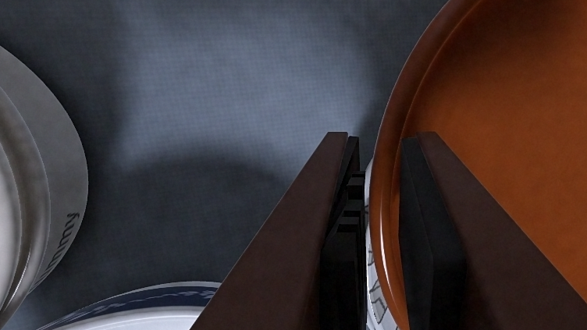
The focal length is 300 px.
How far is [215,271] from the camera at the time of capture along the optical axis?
0.492 feet

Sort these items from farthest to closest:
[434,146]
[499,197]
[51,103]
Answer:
[51,103] > [499,197] > [434,146]

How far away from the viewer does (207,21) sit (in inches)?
5.11

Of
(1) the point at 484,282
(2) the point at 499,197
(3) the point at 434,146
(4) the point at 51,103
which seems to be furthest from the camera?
(4) the point at 51,103

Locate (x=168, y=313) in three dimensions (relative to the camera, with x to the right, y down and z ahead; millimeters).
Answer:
(-29, 38, 90)

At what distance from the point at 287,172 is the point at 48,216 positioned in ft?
0.24

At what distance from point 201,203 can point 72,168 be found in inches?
1.68

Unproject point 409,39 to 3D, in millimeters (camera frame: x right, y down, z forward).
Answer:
(58, -62, 132)

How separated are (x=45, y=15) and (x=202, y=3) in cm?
5.0

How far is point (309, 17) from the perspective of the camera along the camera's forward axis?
0.426 ft

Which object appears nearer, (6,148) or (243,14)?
(6,148)

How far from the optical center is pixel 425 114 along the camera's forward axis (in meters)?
0.07

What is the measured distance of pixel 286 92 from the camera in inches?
5.35

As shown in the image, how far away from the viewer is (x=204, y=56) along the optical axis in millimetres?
132

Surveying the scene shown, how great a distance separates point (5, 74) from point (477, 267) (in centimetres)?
12.9

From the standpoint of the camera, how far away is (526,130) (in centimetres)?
7.4

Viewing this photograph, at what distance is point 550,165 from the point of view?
0.253 feet

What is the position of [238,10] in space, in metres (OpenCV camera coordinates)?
(-0.019, -0.063, 0.129)

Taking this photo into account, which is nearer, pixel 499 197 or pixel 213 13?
pixel 499 197

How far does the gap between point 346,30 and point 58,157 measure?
11.1 centimetres

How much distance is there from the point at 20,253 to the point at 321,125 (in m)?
0.10

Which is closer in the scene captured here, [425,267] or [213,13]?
[425,267]

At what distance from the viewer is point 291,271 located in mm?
27
